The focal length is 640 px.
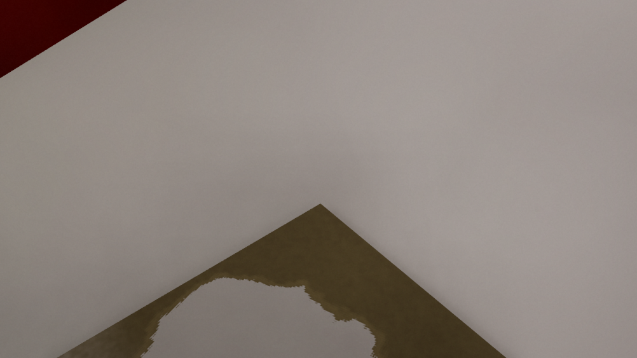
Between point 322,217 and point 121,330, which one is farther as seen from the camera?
point 322,217

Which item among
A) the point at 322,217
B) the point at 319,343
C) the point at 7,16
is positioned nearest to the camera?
the point at 319,343

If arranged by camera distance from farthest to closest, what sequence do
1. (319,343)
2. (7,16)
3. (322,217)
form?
(7,16) > (322,217) > (319,343)

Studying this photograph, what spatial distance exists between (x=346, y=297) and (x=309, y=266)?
0.020 m

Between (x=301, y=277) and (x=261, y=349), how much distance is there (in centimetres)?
3.2

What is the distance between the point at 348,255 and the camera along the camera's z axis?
237mm

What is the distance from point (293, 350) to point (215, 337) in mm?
27

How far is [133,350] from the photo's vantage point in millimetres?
213

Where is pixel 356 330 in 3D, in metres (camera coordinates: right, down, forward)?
(0.013, 0.050, 0.211)

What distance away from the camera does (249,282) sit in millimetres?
231

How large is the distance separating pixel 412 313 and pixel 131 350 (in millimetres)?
94

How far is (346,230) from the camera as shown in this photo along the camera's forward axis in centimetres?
24.7

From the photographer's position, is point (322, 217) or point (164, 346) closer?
point (164, 346)

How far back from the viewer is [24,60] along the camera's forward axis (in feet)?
1.772

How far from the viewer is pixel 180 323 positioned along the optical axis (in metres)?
0.220

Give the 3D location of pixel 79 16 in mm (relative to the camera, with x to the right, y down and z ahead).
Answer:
(-228, -156, 613)

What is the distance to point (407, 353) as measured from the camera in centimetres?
20.3

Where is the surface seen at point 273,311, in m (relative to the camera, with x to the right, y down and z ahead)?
(-0.015, 0.046, 0.220)

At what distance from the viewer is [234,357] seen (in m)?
0.207

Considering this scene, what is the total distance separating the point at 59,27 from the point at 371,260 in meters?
0.471

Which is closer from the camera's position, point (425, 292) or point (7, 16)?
point (425, 292)

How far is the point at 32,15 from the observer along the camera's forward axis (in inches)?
22.08

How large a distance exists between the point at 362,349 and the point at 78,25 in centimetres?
51.4
